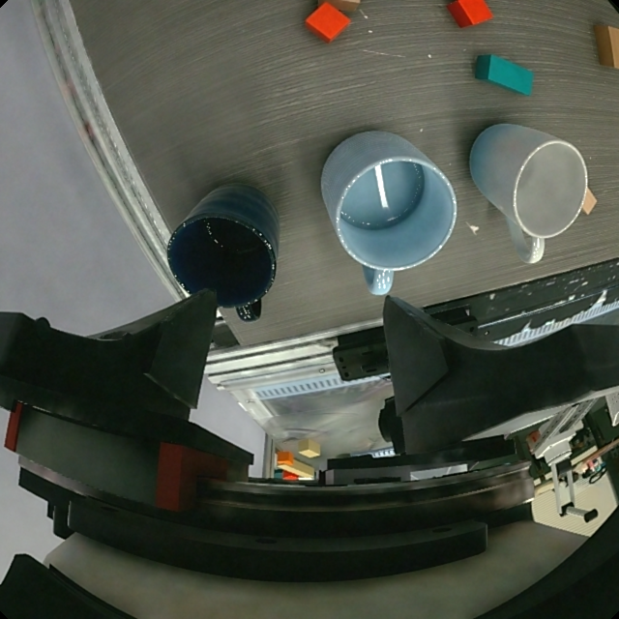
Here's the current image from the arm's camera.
(1) Which lies at a shorter distance from the camera: the teal block at pixel <515, 81> or the red block at pixel <464, 18>?
Solution: The red block.
(2) For this image, determine the depth of point <369, 466>.
Solution: Roughly 0.070 metres.
(3) In three-dimensional space, how far apart are the teal block at pixel <515, 81> and the light blue cup at pixel <408, 195>?
Solution: Roughly 0.159 metres.
